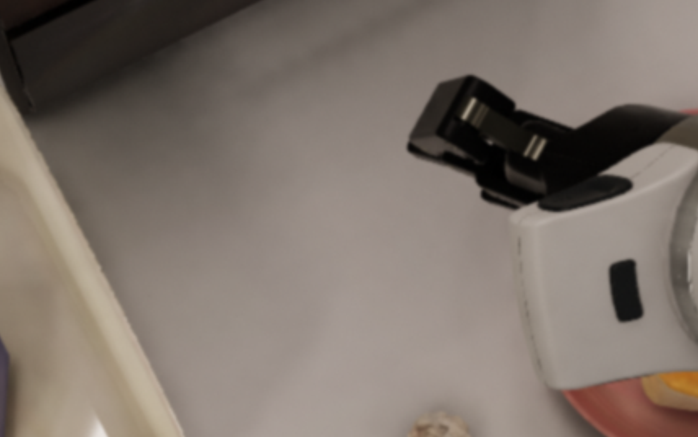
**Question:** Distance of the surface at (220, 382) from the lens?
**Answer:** Approximately 4.4 feet.

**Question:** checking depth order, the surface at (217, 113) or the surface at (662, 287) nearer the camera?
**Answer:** The surface at (662, 287).

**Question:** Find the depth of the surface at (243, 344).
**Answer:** Approximately 4.4 feet.

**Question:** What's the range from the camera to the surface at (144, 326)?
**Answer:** Approximately 4.4 feet.

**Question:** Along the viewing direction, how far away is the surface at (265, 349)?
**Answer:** Approximately 4.4 feet.

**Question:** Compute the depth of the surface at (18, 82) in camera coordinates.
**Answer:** Approximately 4.4 feet.

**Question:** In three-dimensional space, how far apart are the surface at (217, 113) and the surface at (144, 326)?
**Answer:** Approximately 0.4 feet.

